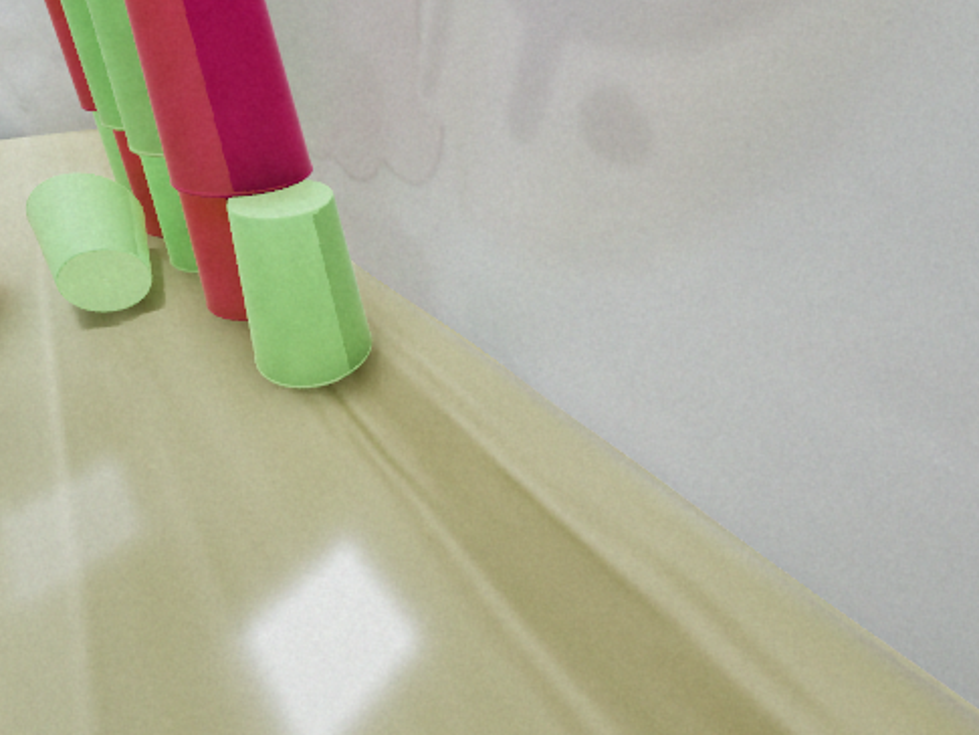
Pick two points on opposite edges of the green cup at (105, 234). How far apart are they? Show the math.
Real span ≈ 6.4 cm
Endpoints: (46, 260), (144, 218)
Apparent span = √((144 − 46)² + (260 − 218)²) = 107 px
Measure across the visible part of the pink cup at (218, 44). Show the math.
Real span ≈ 4.8 cm
Endpoints: (141, 64), (274, 30)
Apparent span = √((274 − 141)² + (64 − 30)²) = 137 px
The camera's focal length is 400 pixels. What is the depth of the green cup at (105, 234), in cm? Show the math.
Depth = focal length × real span / apparent span = 400 × 6.4 / 107 = 23.9 cm
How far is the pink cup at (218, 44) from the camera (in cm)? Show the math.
Depth = focal length × real span / apparent span = 400 × 4.8 / 137 = 14.0 cm
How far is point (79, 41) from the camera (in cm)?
21.8
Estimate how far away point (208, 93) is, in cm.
14.1
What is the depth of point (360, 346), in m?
0.200
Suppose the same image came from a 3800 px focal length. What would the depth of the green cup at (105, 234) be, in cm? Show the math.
Depth = focal length × real span / apparent span = 3800 × 6.4 / 107 = 227.3 cm
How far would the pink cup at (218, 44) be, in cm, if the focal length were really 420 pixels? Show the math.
Depth = focal length × real span / apparent span = 420 × 4.8 / 137 = 14.7 cm
